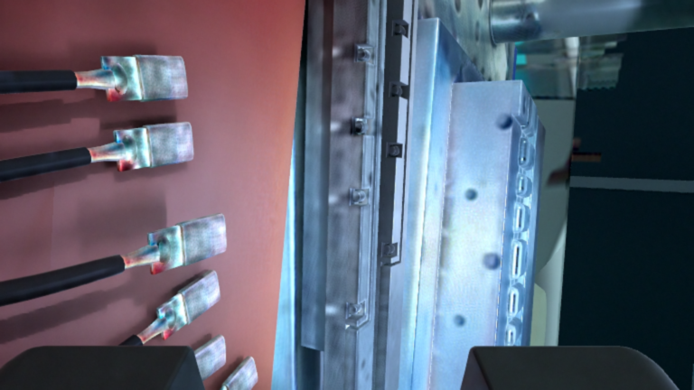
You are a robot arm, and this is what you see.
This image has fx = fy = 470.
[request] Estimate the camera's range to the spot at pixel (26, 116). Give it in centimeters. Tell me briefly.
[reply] Around 7.5cm.
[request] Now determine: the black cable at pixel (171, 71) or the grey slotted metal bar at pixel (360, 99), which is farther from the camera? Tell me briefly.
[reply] The grey slotted metal bar, by depth.
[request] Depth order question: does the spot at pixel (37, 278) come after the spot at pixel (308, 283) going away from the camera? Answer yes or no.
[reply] no
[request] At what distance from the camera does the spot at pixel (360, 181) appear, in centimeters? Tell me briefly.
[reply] It's roughly 13.6cm from the lens.
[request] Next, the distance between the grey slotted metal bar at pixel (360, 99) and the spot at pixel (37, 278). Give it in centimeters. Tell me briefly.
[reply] They're about 9.2cm apart.
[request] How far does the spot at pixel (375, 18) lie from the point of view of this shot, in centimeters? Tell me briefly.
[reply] Roughly 13.5cm.
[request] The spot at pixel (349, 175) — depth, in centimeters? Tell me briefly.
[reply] I'd say 13.8cm.
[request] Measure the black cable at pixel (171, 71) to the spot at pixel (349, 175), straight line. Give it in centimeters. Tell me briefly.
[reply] Estimated: 6.1cm.
